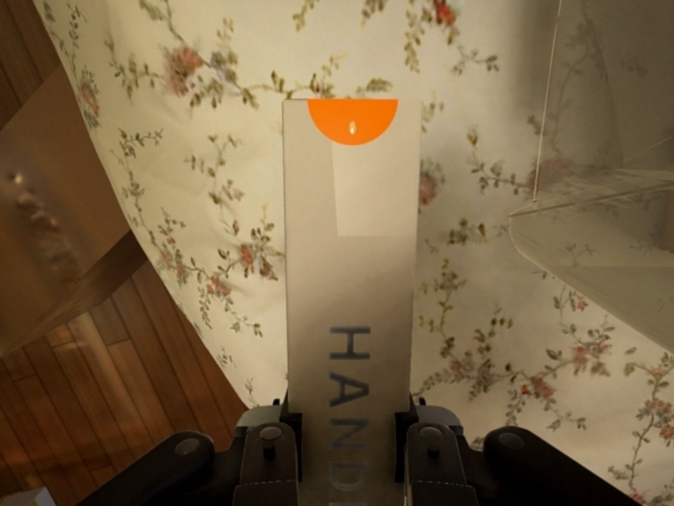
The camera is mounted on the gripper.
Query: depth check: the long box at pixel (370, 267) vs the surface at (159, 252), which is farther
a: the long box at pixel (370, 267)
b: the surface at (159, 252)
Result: b
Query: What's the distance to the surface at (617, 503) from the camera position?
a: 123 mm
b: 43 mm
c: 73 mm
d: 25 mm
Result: c
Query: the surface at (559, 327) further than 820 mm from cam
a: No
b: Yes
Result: a
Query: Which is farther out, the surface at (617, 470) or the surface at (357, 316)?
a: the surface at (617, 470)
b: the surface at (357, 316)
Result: a
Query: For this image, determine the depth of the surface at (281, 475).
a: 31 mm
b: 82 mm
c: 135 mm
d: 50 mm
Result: b
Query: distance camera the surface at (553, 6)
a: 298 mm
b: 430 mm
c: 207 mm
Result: a
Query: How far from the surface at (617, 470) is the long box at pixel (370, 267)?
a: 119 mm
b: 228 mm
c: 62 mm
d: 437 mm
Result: d
